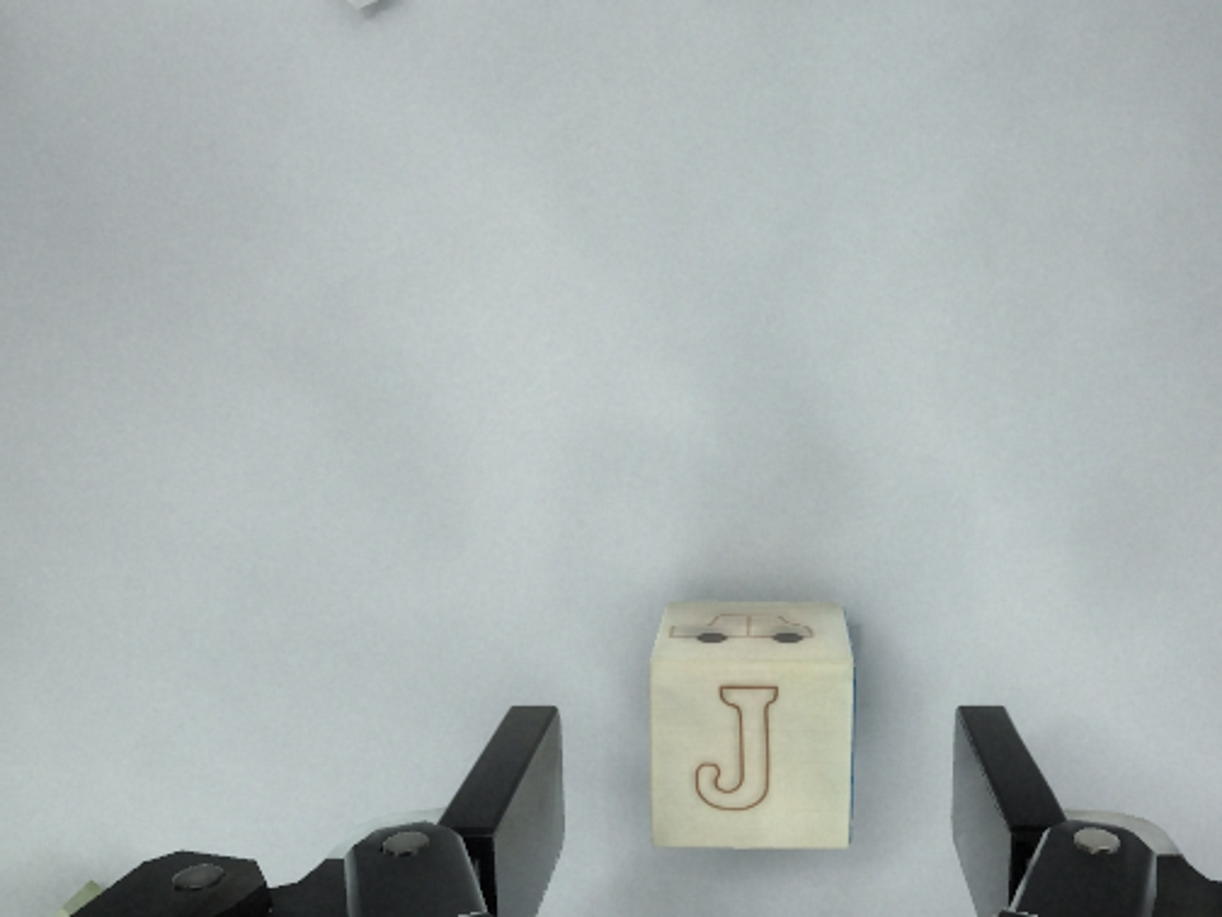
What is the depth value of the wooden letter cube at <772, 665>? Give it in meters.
around 0.165 meters

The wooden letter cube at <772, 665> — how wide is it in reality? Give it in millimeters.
around 29 millimeters

